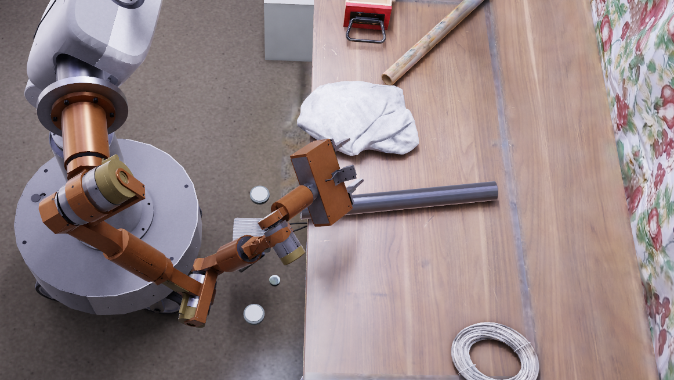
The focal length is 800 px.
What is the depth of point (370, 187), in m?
1.840
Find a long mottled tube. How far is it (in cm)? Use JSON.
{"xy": [408, 61], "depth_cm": 197.1}
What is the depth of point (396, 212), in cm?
181.3
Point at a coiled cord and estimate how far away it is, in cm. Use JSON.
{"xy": [470, 374], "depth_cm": 162.6}
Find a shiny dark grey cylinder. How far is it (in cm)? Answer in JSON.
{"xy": [362, 200], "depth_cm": 177.4}
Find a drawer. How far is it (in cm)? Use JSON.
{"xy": [371, 10], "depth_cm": 198.7}
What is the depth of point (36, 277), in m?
2.339
